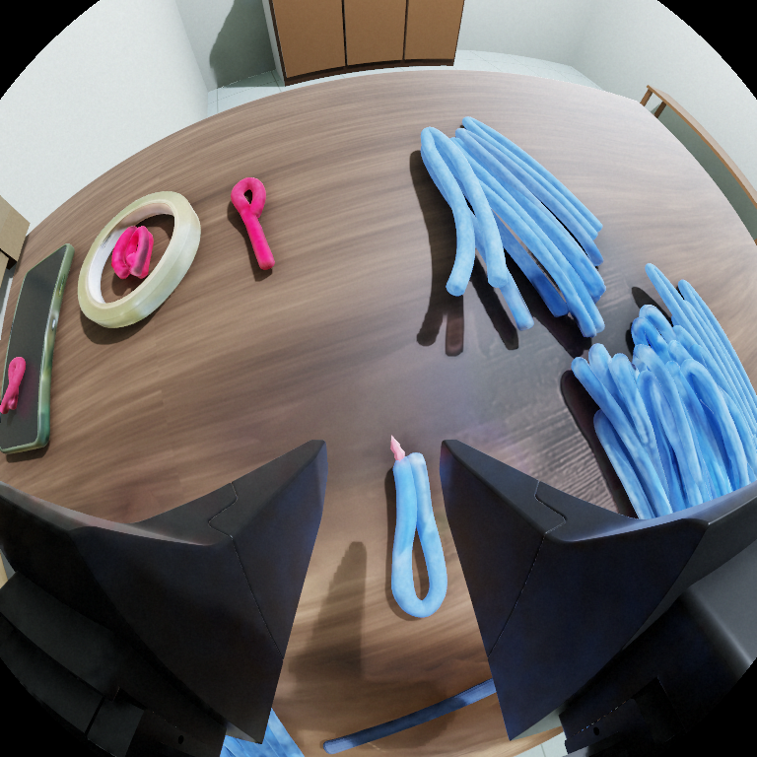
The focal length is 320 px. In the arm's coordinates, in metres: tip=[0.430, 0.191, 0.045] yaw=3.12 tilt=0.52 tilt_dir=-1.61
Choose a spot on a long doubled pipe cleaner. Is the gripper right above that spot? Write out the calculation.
Long doubled pipe cleaner: pixel (467, 121)
Spot straight below the gripper: (380, 459)
Error right in the picture ≈ 0.069 m
Error up in the picture ≈ 0.242 m
Picture right, in the arm's axes = (cos(yaw), sin(yaw)) = (cos(3.12), sin(3.12)) = (-1.000, 0.022)
Picture up, in the arm's axes = (-sin(yaw), cos(yaw)) = (-0.022, -1.000)
Move = error right × picture right + error up × picture up = 0.069 × (-1.000, 0.022) + 0.242 × (-0.022, -1.000) = (-0.074, -0.240) m
Target = tip + move = (0.430, 0.191) + (-0.074, -0.240) = (0.356, -0.049) m
Length of the move = √((-0.074)² + (-0.240)²) = 0.251 m
Lined up (within 0.02 m)? 0.251 ≥ 0.02, so no
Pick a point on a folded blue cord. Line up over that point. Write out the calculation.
Folded blue cord: pixel (407, 497)
Spot straight below the gripper: (380, 459)
Error right in the picture ≈ 0.010 m
Error up in the picture ≈ -0.015 m
Picture right, in the arm's axes = (cos(yaw), sin(yaw)) = (cos(3.12), sin(3.12)) = (-1.000, 0.022)
Picture up, in the arm's axes = (-sin(yaw), cos(yaw)) = (-0.022, -1.000)
Move = error right × picture right + error up × picture up = 0.010 × (-1.000, 0.022) + (-0.015) × (-0.022, -1.000) = (-0.010, 0.015) m
Target = tip + move = (0.430, 0.191) + (-0.010, 0.015) = (0.420, 0.206) m
Length of the move = √((-0.010)² + 0.015²) = 0.018 m
Lined up before moving (within 0.02 m)? 0.018 < 0.02, so yes
